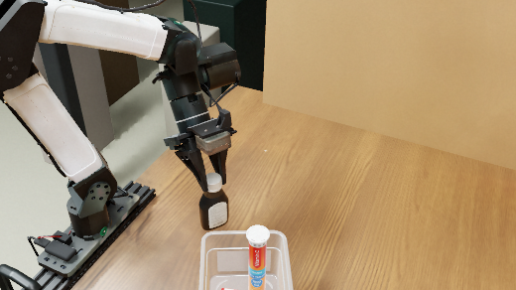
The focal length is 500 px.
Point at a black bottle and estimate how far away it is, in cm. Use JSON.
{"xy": [214, 206], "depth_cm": 84.2}
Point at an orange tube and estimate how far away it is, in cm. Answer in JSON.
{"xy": [261, 250], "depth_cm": 73.4}
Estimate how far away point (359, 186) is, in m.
1.023
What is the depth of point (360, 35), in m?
1.078
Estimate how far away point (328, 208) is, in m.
0.971
